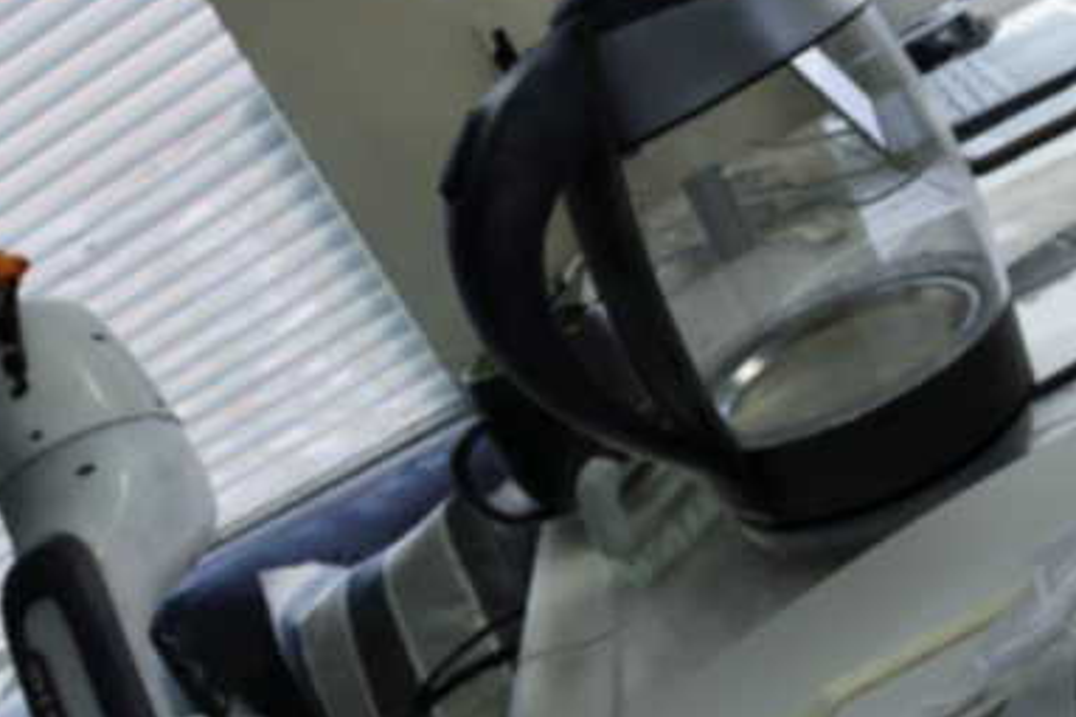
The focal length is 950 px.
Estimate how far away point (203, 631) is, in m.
1.415
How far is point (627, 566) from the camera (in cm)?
46.8
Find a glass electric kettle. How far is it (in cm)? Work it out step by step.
Position in the image: (835, 392)
Edge pixels: (522, 390), (940, 111)
Apparent size = sqrt((940 - 522)^2 + (390 - 111)^2) = 503 px
Actual size: about 18.5 cm
Distance from the camera = focal length * actual size / apparent size = 950 * 18.5 / 503 = 34.9 cm
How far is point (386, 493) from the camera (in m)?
1.411
